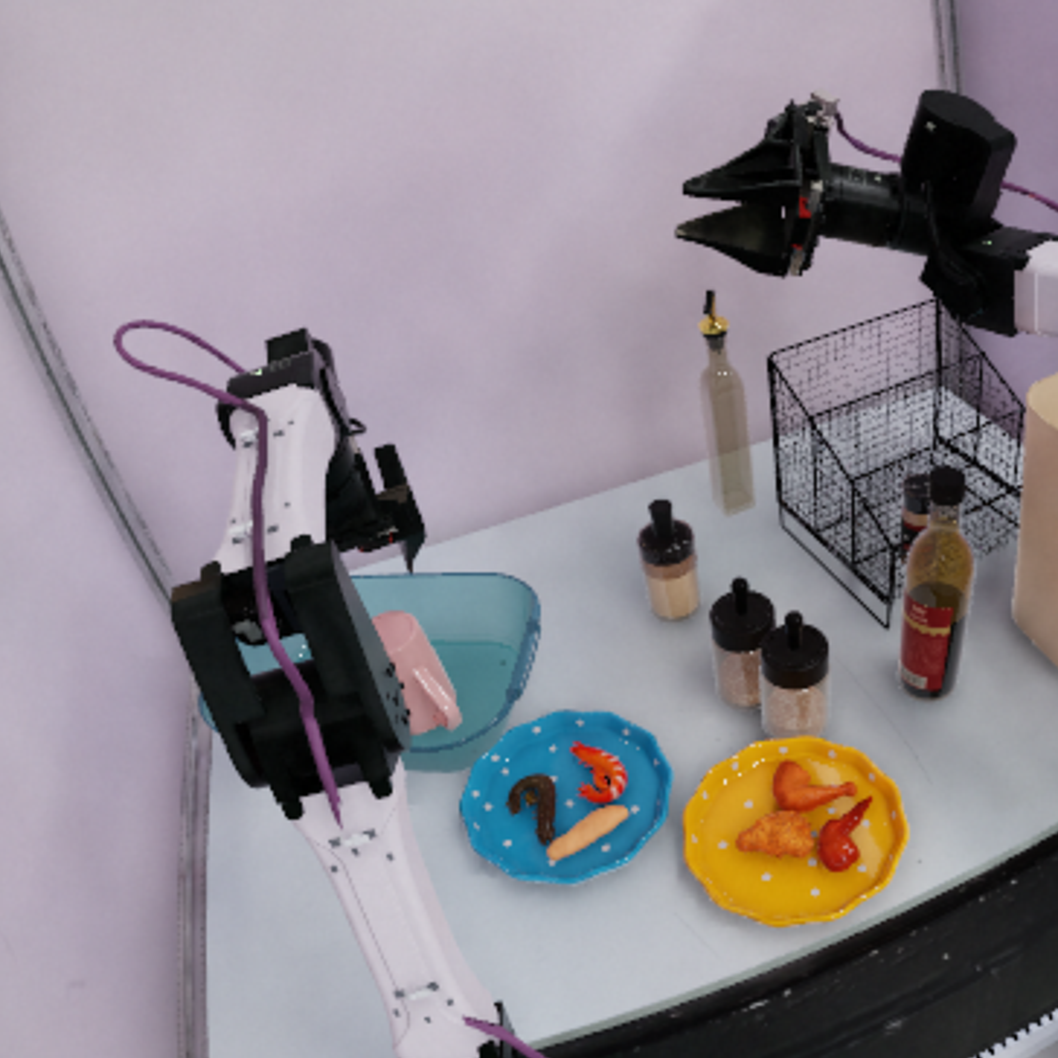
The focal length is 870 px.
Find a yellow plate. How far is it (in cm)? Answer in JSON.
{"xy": [722, 803], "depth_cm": 73.2}
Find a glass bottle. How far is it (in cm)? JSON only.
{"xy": [728, 437], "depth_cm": 101.8}
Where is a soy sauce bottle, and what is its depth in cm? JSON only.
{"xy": [946, 571], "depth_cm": 68.4}
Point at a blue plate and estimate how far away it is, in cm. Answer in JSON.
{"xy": [486, 826], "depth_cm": 76.3}
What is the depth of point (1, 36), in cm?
71.1
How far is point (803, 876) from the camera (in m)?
0.653
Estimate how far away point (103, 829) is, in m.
0.721
